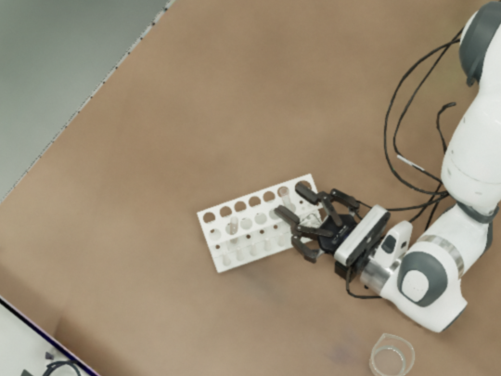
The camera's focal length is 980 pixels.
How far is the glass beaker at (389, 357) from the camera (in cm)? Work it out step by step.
Actual size ≈ 7.5 cm
Opposite edges: (373, 347), (409, 370)
Size in pixels = √((409 - 373)² + (370 - 347)²) = 43 px
Distance = focal length × actual size / size in pixels = 980 × 7.5 / 43 = 170.9 cm
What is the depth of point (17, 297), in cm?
191.4
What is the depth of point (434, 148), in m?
1.919
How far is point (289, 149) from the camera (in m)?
1.937
